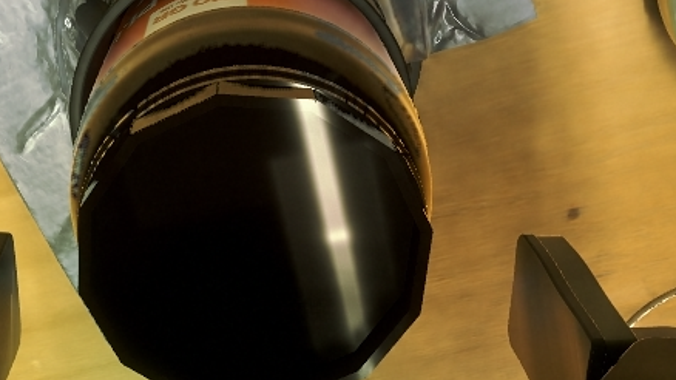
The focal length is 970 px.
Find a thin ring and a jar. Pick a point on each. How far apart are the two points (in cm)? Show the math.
Thin ring: at (667, 297), depth: about 31.1 cm
Jar: at (224, 206), depth: about 16.5 cm
Offset in the image plane: about 14.9 cm
Depth offset = 31.1 - 16.5 = 14.6 cm
Total distance = sqrt(offset in the image plane^2 + depth offset^2) = sqrt(14.9^2 + 14.6^2) = 20.9 cm
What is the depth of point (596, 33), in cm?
28.5
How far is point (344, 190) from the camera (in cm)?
16.4
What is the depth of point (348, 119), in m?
0.154
